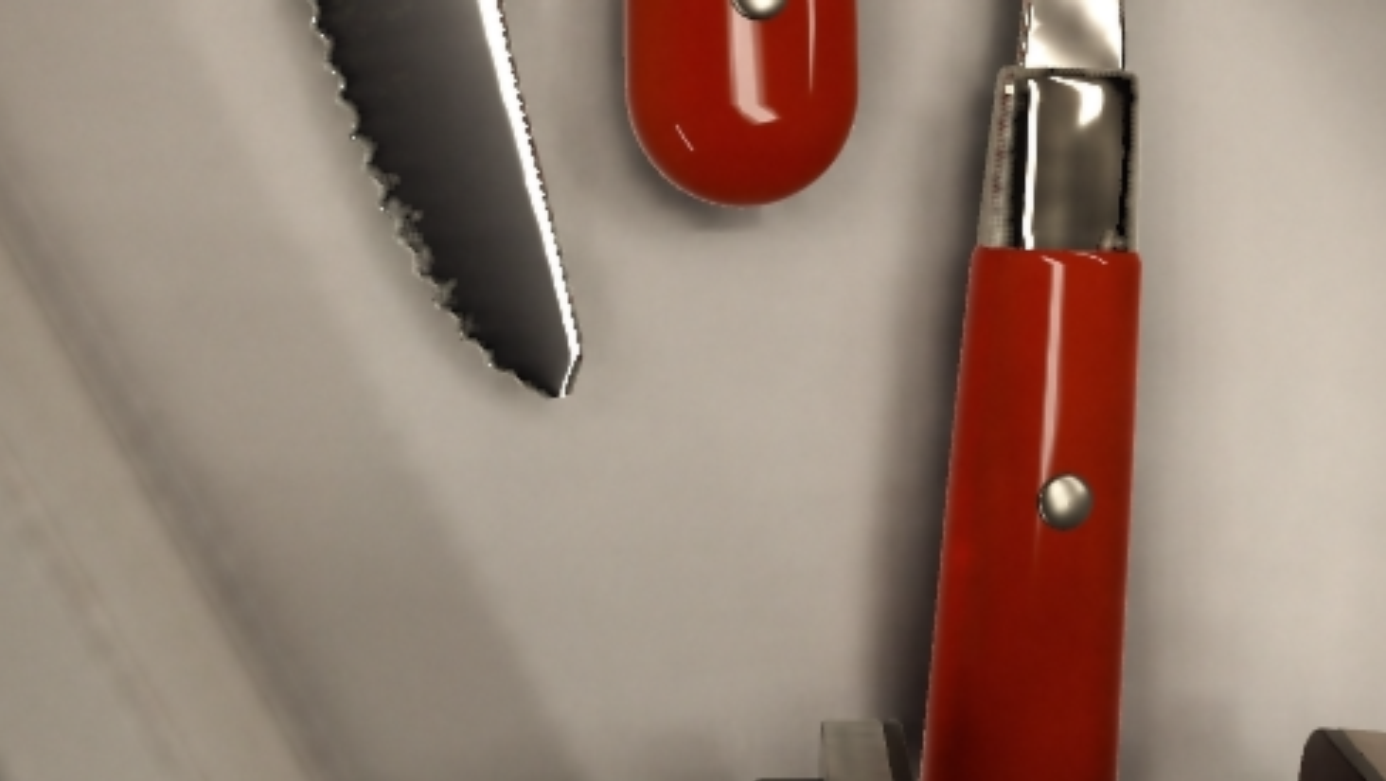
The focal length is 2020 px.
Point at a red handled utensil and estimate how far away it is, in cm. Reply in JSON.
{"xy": [1040, 538], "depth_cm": 16.7}
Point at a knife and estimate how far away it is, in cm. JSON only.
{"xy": [464, 203], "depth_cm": 16.0}
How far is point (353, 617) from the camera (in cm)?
16.9
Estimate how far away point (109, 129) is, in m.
0.158
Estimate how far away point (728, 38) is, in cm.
15.5
